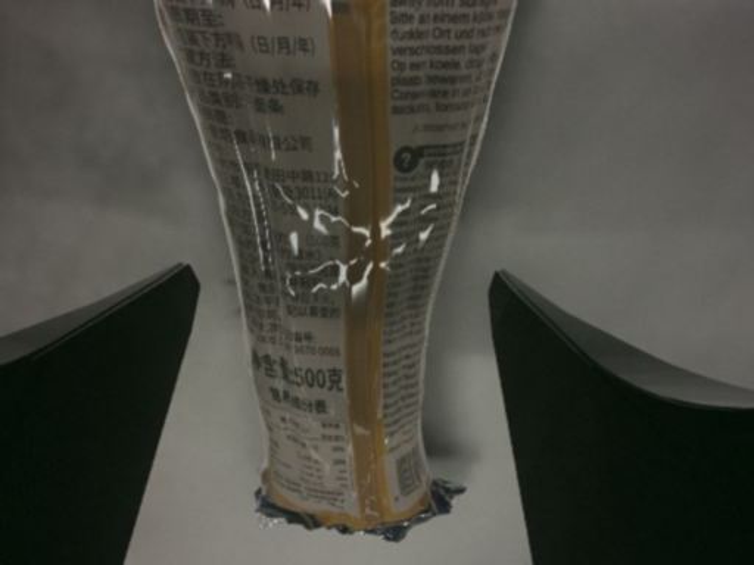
what sideways move puts the gripper in line with pixel (68, 233)? No need to be exact. Reply in plain English.
Answer:
About 0.08 meters to the left, I think.
if the hand moves 0.04 meters straight ahead, does it still fall short of pixel (68, 233)
(yes/no)
Answer:
No
How far away from the viewer does pixel (150, 169) sit? No need to be exact. Reply in plain English.
Answer:
Depth: 0.15 meters.
How far the fingers are from pixel (214, 311)? No need to be exact. Reply in plain English.
Answer:
Close to 0.06 meters.
How far across, left or right, is pixel (150, 169) from the jaws? No need to be exact. Reply in plain English.
Answer:
About 0.05 meters to the left.
